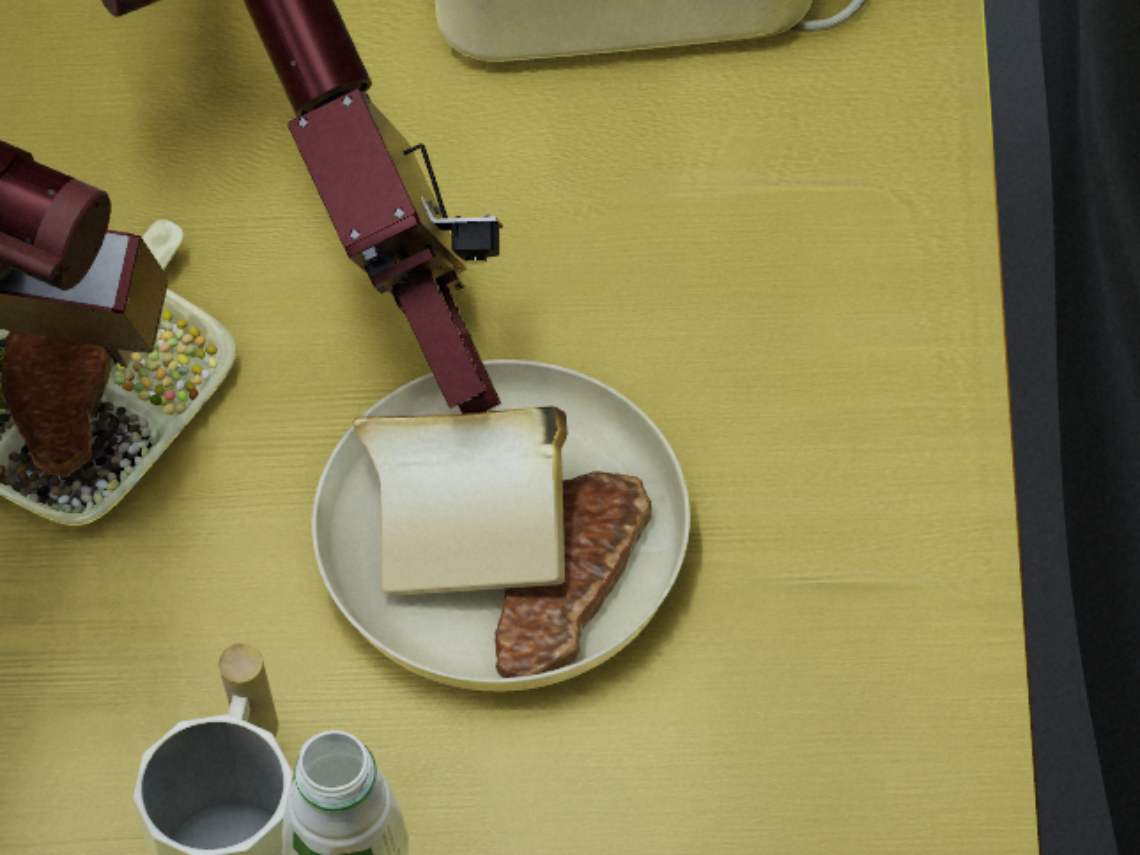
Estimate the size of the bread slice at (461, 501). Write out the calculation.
True size ≈ 10.5 cm
Edge pixels: (380, 506), (562, 495)
Size in pixels = √((562 - 380)² + (506 - 495)²) = 182 px
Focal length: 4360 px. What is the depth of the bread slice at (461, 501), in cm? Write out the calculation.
Distance = focal length · true size / size in pixels = 4360 · 10.5 / 182 = 251.5 cm
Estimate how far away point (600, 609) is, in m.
2.43
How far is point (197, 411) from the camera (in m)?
2.48
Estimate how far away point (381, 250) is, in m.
2.36
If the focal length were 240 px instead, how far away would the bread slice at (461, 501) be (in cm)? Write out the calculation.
Distance = focal length · true size / size in pixels = 240 · 10.5 / 182 = 13.8 cm
